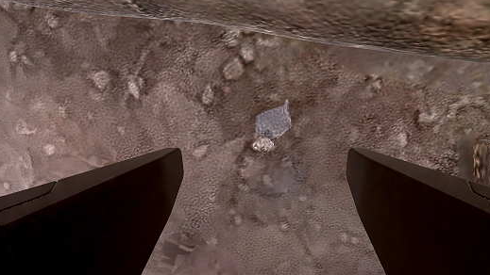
Query: Measure the width of the blue grey stone at column 268, row 127 from the image.
Result: approximately 2 cm
Query: For this image, determine the depth of the blue grey stone at column 268, row 127.
Result: approximately 15 cm
